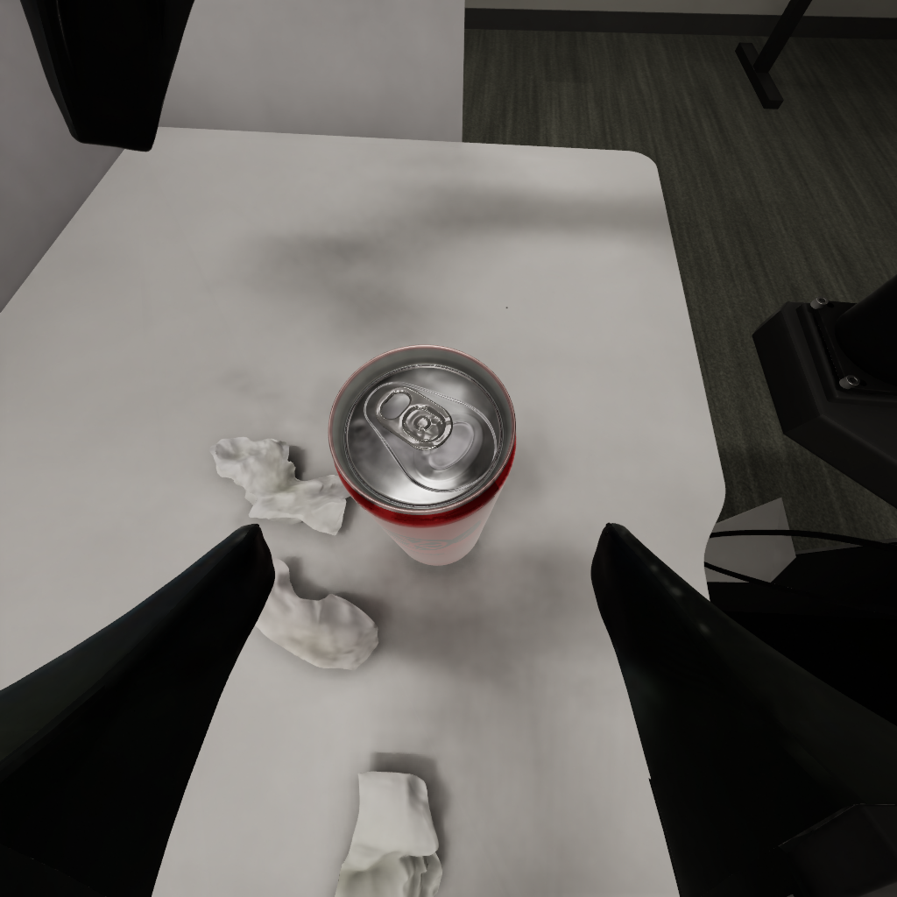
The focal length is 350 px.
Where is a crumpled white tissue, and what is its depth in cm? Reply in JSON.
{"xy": [393, 828], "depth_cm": 16.4}
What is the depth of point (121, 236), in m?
0.34
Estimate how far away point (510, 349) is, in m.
0.29
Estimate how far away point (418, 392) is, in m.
0.11
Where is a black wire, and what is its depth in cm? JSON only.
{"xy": [850, 539], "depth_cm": 28.6}
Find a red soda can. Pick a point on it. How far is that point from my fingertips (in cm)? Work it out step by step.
Where the fingertips would meet: pixel (431, 547), depth: about 11.0 cm
Red soda can: pixel (435, 451), depth: about 10.1 cm
Ahead = object depth - fingertip depth = 10.1 - 11.0 = -0.9 cm
Right of the fingertips: about 0.1 cm
Down from the fingertips: about -2.9 cm
Total distance = sqrt(ahead^2 + right^2 + down^2) = sqrt((-0.9)^2 + 0.1^2 + (-2.9)^2) = 3.0 cm
